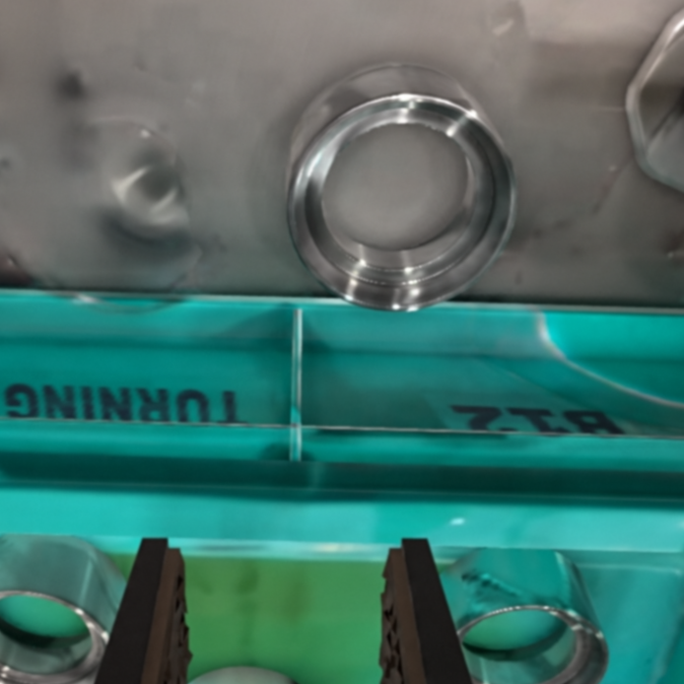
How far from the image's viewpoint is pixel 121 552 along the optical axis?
0.413m

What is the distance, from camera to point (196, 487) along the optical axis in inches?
9.26

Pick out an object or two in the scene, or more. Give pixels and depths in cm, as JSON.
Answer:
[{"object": "silver ring", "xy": [13, 565], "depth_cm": 38.5}]

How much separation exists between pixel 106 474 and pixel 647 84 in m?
0.219

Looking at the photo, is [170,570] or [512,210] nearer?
[170,570]

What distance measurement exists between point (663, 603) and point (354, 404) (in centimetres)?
21.9

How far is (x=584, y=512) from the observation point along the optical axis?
0.242m

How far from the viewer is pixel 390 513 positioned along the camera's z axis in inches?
9.48

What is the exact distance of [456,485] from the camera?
9.45 inches

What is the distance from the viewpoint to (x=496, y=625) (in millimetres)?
442

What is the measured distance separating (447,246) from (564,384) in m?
0.062

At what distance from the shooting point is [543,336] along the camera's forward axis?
0.348 meters

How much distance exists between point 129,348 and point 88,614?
0.400ft

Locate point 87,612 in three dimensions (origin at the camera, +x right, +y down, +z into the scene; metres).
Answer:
(-0.106, 0.112, 0.380)

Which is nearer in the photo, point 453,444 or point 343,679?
point 453,444

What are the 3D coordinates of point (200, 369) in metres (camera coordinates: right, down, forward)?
(-0.049, 0.009, 0.325)

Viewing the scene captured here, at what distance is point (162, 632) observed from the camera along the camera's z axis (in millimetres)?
125
